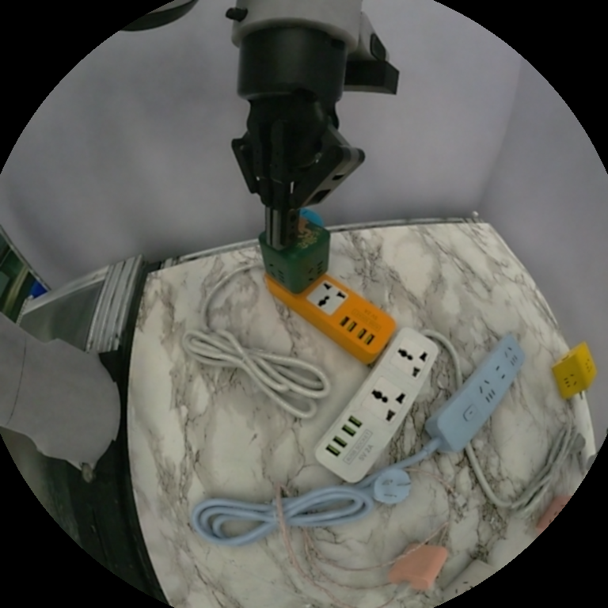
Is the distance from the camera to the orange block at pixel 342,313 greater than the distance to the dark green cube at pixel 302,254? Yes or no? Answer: yes
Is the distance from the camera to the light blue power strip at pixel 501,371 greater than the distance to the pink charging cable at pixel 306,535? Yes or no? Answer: yes
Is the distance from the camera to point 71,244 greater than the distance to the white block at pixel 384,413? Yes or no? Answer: yes
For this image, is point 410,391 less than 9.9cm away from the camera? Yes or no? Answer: no
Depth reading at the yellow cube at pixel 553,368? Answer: 18.6cm
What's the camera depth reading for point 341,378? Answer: 22.5cm
